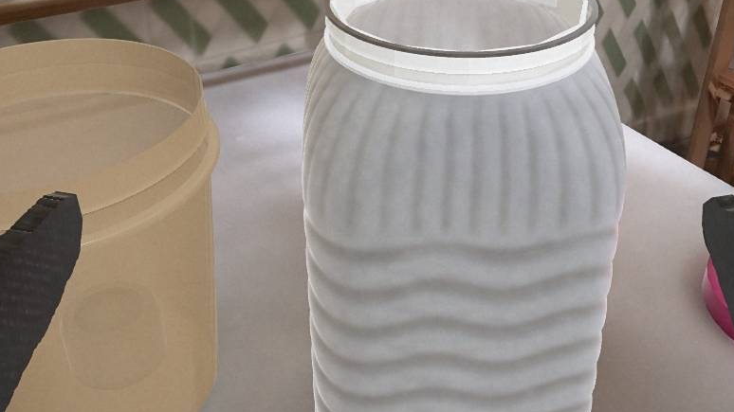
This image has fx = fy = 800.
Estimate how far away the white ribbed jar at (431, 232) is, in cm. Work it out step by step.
Actual size ≈ 9.6 cm
Edges: (305, 232), (618, 232)
Size in the image = 618 − 305 = 313 px
Distance = focal length × actual size ÷ size in the image = 800 × 9.6 ÷ 313 = 24.5 cm
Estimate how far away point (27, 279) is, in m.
0.110
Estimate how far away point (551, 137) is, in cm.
22.4
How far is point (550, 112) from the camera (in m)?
0.225
